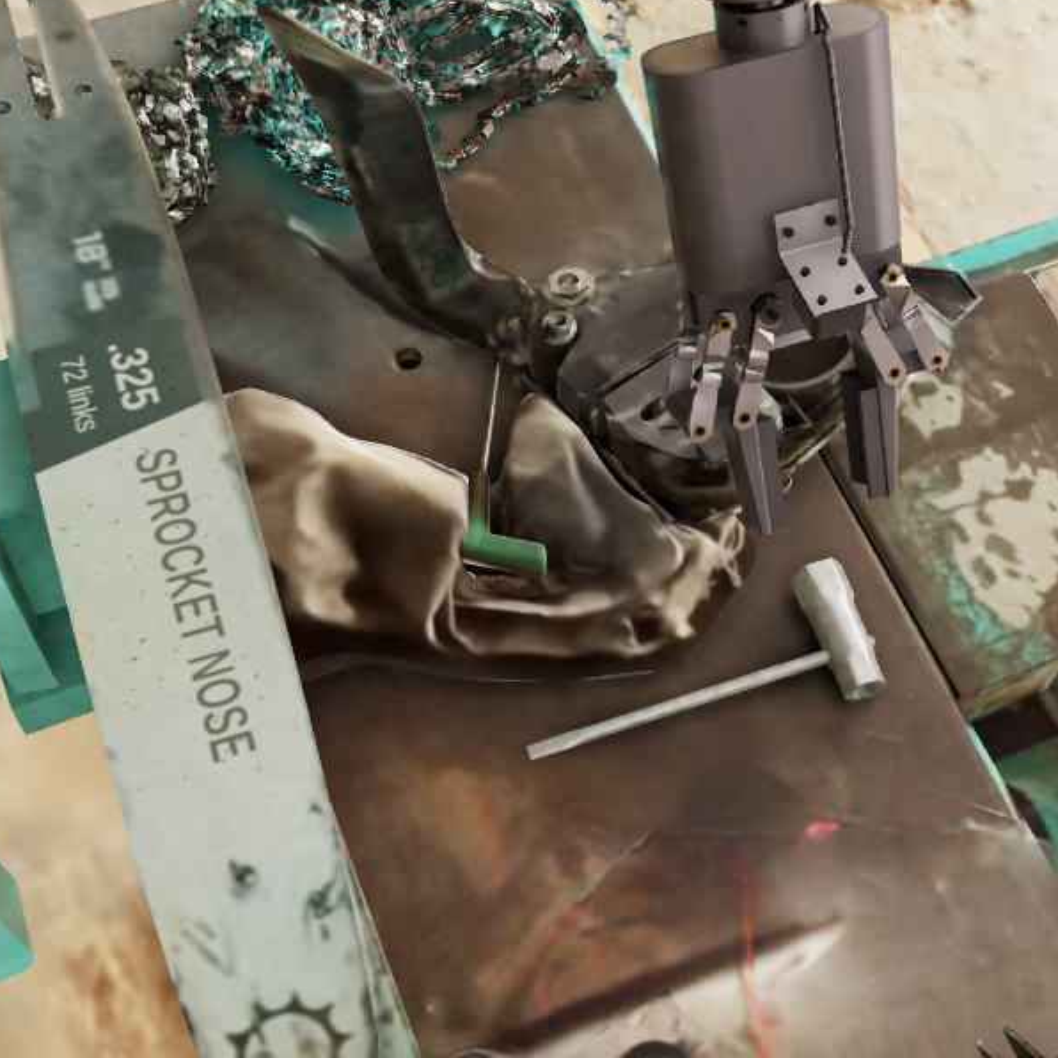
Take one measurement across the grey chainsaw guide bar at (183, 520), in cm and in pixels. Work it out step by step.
Physical size ≈ 7.5 cm
Edge pixels: (55, 554), (253, 502)
Apparent size = √((253 − 55)² + (554 − 502)²) = 205 px
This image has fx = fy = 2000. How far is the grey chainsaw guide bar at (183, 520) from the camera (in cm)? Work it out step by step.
Distance = focal length × physical size / apparent size = 2000 × 7.5 / 205 = 73.2 cm
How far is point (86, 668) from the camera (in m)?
0.73
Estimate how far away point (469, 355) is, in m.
0.98
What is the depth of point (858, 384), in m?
0.86
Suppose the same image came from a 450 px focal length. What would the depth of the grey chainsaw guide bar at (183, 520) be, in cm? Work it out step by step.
Distance = focal length × physical size / apparent size = 450 × 7.5 / 205 = 16.5 cm
